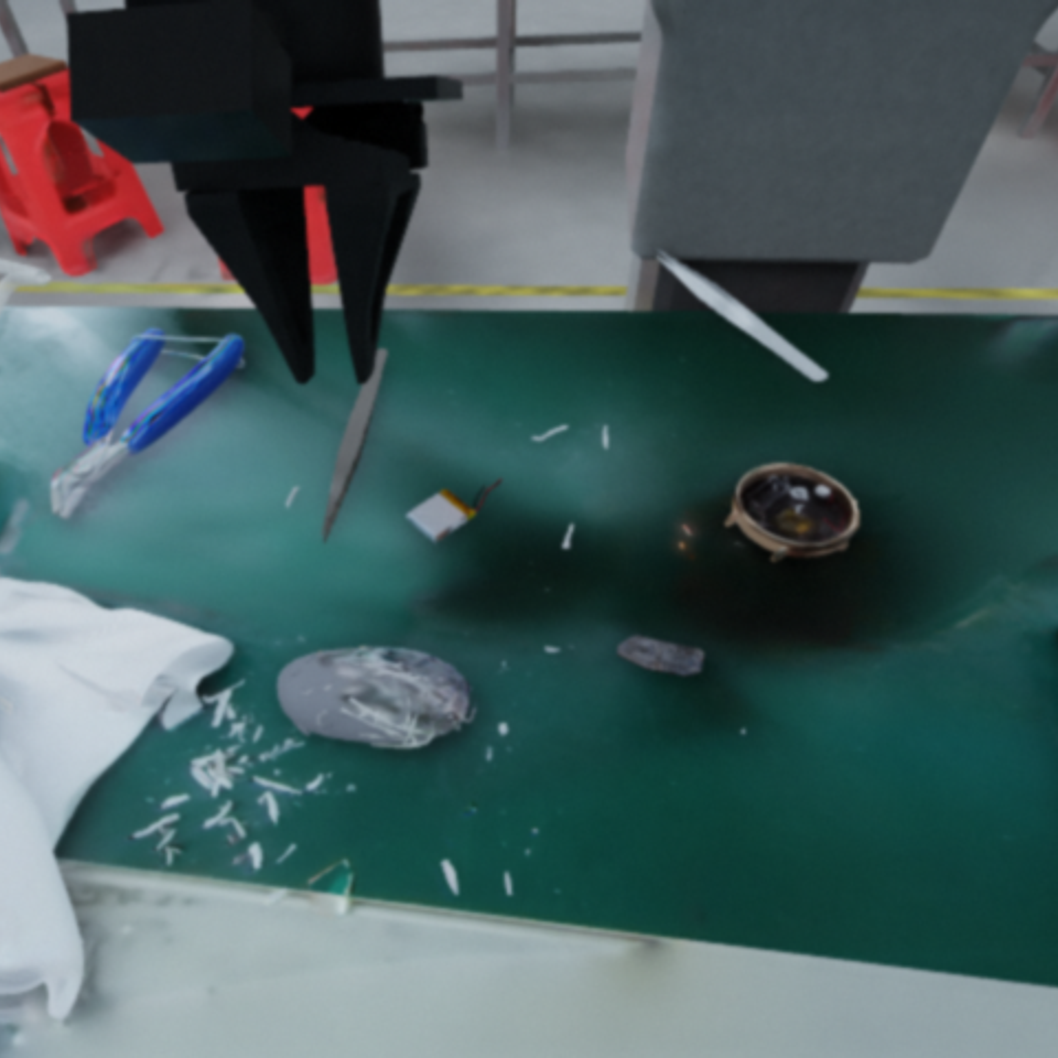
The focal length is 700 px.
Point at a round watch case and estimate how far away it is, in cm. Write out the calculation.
Pixel: (779, 521)
Opposite edges: (745, 476), (843, 550)
Size in pixels = √((843 - 745)² + (550 - 476)²) = 123 px
Real size ≈ 4.5 cm
Distance from the camera = focal length · real size / size in pixels = 700 · 4.5 / 123 = 25.6 cm
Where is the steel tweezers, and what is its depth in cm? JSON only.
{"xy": [759, 327], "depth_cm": 35.7}
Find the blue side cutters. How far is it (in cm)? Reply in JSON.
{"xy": [100, 417], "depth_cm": 32.9}
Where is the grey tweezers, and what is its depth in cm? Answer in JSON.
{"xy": [353, 452], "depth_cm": 31.1}
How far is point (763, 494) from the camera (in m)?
0.282
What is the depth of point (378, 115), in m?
0.249
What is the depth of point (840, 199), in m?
0.377
